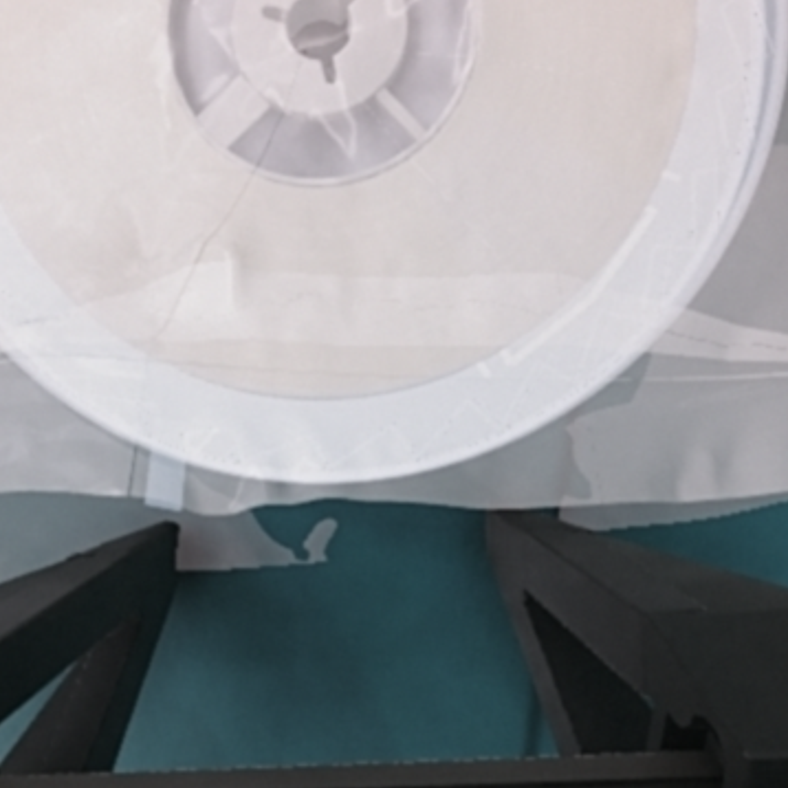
To get the tool pointing straight at point column 337, row 518, which way do I go and by how much (meters)? 0.002 right / 0.001 up
What is the forward (approach-axis) distance from the jaw tips to point column 337, row 518 (meters)? Leave out the unit. 0.006
